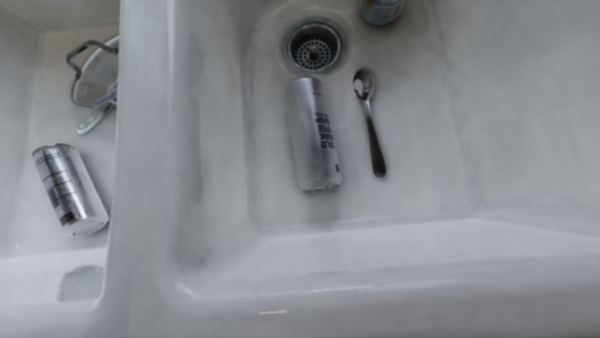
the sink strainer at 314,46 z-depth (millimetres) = 377
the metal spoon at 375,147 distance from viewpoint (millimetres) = 326
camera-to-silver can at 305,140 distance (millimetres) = 285
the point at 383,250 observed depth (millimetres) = 184
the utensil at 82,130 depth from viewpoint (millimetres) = 423
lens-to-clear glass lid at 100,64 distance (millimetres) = 386
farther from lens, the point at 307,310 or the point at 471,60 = point at 471,60
